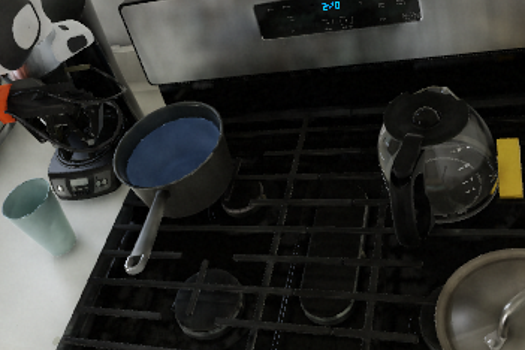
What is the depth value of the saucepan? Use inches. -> 39.4 inches
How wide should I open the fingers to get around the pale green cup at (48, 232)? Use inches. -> 2.9 inches
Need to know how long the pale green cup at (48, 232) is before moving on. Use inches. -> 5.6 inches
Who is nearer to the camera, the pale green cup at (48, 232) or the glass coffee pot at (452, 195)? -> The glass coffee pot
